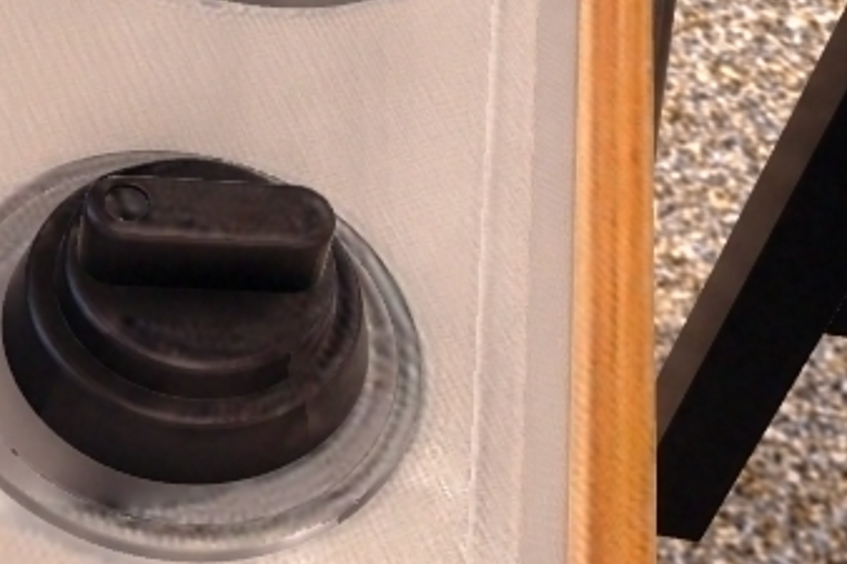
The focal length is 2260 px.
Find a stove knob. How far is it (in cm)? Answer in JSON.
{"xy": [161, 261], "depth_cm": 20.9}
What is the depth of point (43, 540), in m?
0.212
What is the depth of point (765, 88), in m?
1.044
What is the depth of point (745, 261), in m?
0.765
